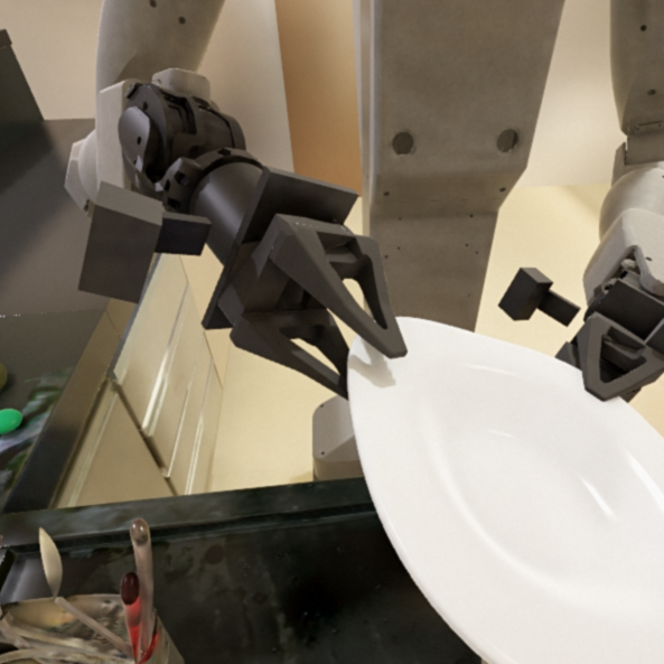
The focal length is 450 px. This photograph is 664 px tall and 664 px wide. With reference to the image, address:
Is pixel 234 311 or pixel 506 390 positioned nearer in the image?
pixel 234 311

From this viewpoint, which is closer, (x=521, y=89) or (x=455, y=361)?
(x=455, y=361)

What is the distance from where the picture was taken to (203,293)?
5.540 feet

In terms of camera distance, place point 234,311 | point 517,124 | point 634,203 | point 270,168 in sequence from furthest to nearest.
point 634,203, point 517,124, point 234,311, point 270,168

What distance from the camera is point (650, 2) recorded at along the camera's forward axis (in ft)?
1.79

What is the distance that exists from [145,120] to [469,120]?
349mm

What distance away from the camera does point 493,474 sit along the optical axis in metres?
0.23

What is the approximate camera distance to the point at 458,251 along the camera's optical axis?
0.67 m

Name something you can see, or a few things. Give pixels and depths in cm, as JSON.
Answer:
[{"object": "white plate", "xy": [639, 574], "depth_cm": 19.3}]

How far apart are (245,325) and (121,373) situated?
0.81 m

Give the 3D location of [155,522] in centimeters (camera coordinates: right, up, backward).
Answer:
(-19.8, -22.4, -52.5)

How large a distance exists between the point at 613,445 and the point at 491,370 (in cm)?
8.8

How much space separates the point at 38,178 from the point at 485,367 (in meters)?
1.50

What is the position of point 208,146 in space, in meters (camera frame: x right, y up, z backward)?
(-0.076, 0.118, -0.316)

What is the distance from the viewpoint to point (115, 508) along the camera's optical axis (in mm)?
544

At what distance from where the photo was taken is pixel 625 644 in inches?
5.44

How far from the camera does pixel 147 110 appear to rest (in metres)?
0.31

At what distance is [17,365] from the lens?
76.2 cm
